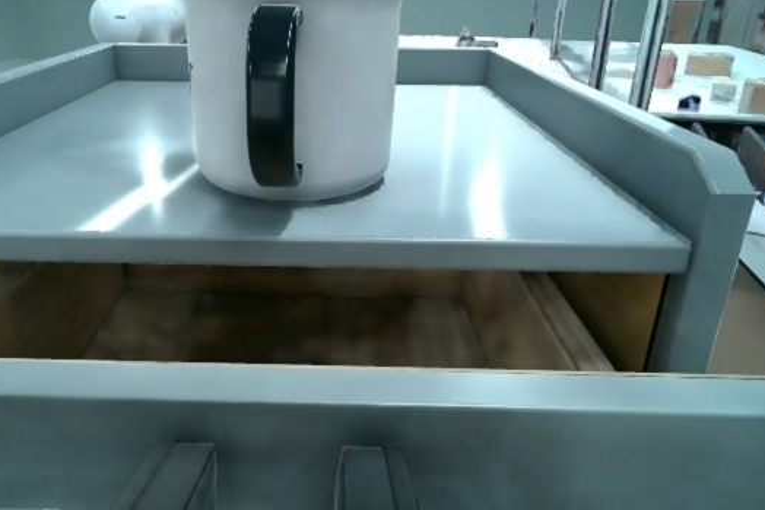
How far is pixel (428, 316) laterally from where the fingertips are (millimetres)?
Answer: 85 millimetres right
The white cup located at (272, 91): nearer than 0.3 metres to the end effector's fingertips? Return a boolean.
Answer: True
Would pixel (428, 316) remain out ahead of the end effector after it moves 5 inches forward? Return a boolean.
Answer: True
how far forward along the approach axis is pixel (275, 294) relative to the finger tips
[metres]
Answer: 0.318 metres
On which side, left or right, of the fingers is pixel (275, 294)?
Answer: Left
